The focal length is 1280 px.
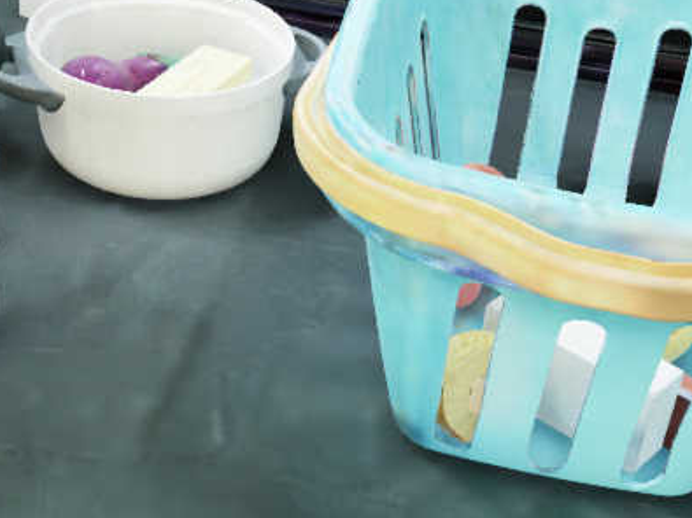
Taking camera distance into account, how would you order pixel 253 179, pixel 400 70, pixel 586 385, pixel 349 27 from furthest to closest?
1. pixel 253 179
2. pixel 400 70
3. pixel 586 385
4. pixel 349 27

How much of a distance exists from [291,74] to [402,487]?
0.210 meters

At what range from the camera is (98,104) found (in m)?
0.519

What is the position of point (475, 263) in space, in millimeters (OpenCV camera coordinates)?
(36, 1, 351)

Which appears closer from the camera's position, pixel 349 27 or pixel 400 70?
pixel 349 27

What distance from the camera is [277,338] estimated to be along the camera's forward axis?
0.485m

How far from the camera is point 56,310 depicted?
0.487 meters

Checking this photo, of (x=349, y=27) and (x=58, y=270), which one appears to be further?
(x=58, y=270)

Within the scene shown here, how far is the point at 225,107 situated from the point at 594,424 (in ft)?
0.691

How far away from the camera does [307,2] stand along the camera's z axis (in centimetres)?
70.2

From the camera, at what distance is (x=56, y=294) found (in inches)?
19.47

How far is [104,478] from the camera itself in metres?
0.417

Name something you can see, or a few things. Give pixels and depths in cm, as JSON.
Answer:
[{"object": "teal basket", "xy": [650, 261], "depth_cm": 32.5}]

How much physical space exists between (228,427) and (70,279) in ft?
0.342

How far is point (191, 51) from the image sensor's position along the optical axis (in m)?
0.621

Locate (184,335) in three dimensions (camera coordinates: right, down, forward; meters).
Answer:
(-0.061, 0.029, 0.482)

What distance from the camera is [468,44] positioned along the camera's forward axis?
0.552 meters

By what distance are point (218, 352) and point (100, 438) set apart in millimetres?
61
